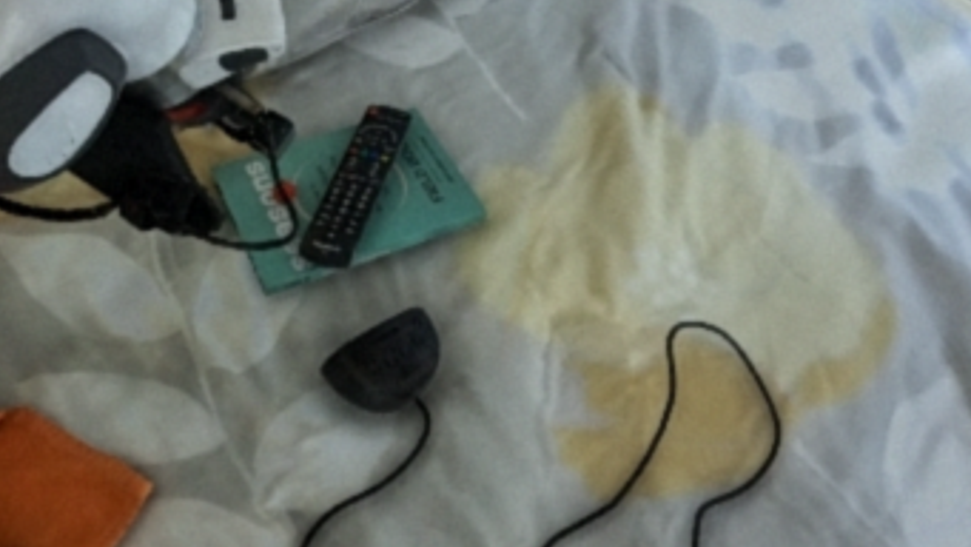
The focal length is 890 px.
Query: What is the depth value of the teal book at (402, 209)?
Result: The teal book at (402, 209) sits about 87.7 cm away.
Query: From the camera, how far is the black corded electronic gadget?
Result: Depth: 75.0 cm.
Query: Along the viewing direction, how far away is the black remote control?
Result: The black remote control sits about 92.8 cm away.
Query: Ignore everything else; how wide is the black corded electronic gadget?
Result: About 9.5 cm.
